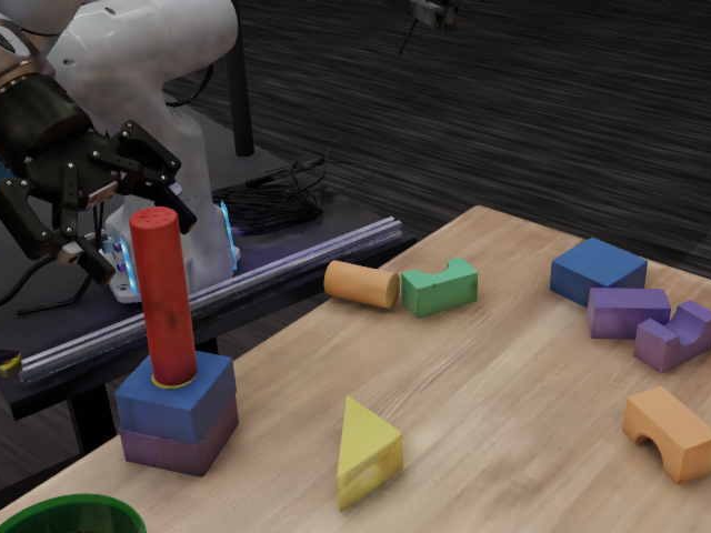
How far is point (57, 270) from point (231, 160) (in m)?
0.420

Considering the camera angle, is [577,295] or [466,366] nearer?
[466,366]

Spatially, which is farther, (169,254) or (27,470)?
(27,470)

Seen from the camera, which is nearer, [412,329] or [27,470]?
[412,329]

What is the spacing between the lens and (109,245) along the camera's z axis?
4.067 feet

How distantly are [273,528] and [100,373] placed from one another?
18.24 inches

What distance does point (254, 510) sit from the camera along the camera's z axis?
0.752m

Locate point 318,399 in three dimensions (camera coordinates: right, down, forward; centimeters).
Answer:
(-3.5, 12.7, 87.2)

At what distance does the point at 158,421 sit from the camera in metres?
0.770

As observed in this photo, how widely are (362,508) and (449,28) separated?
74.5cm

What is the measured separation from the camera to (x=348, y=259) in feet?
4.299

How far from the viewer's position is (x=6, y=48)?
67.6 centimetres

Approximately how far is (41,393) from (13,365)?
5.1cm

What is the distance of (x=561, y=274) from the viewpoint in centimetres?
99.5

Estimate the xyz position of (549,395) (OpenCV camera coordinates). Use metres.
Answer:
(0.183, 0.123, 0.860)

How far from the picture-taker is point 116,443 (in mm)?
831

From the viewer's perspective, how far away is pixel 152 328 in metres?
0.749
